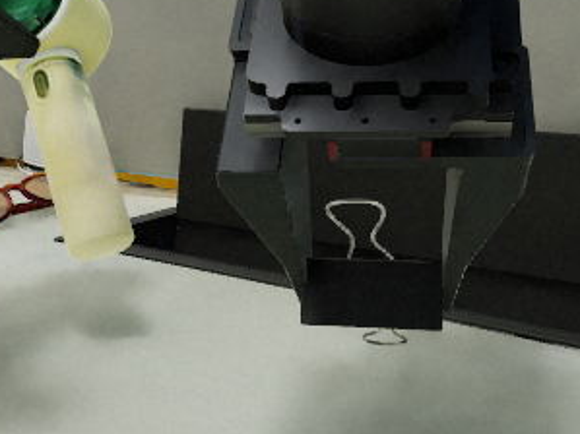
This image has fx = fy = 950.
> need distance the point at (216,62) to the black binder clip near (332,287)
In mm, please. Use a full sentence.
The actual distance between the point at (216,62) and the black binder clip near (332,287) is close to 397 mm.
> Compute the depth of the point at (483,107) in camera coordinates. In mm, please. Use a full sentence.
The picture puts the point at (483,107) at a depth of 281 mm.
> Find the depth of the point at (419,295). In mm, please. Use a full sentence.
The scene depth at the point at (419,295) is 338 mm.
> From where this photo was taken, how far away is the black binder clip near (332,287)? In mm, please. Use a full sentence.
The depth of the black binder clip near (332,287) is 344 mm.
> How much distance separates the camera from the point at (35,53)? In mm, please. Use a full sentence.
Judging by eye, the point at (35,53) is 446 mm from the camera.
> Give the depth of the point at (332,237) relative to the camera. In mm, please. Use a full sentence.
The range from the camera to the point at (332,237) is 619 mm.
